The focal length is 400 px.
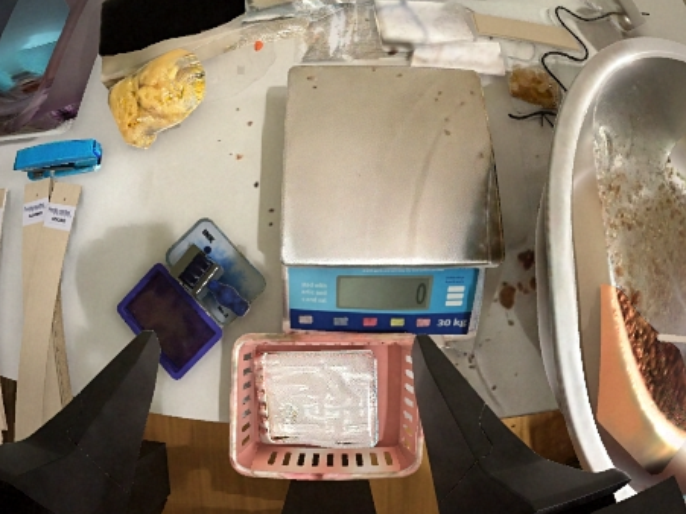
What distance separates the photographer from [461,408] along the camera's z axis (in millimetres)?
97

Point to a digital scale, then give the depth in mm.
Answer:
(347, 250), 324 mm

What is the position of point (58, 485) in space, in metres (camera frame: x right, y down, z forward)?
(-0.065, 0.057, 0.066)

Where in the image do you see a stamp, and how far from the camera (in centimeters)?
(184, 272), 37.4 centimeters

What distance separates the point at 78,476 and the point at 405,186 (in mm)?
308

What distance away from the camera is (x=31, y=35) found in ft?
0.963

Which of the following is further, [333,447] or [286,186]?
[333,447]

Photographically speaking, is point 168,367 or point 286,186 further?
point 168,367

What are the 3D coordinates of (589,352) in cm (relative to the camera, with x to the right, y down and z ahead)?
(28.3, 11.4, 38.8)

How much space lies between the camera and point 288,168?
1.095 ft

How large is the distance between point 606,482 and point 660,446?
0.438 metres

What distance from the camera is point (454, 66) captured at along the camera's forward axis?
0.442 metres

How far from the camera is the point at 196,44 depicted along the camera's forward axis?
1.339ft

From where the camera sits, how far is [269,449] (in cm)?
36.5

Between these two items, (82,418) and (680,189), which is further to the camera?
(680,189)

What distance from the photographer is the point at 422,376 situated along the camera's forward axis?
118 millimetres

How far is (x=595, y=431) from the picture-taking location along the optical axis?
0.779 ft

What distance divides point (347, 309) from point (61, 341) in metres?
0.335

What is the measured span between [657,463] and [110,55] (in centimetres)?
81.4

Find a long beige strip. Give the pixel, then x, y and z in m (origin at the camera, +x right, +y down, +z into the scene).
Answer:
[26,368], at (-0.363, 0.142, 0.346)
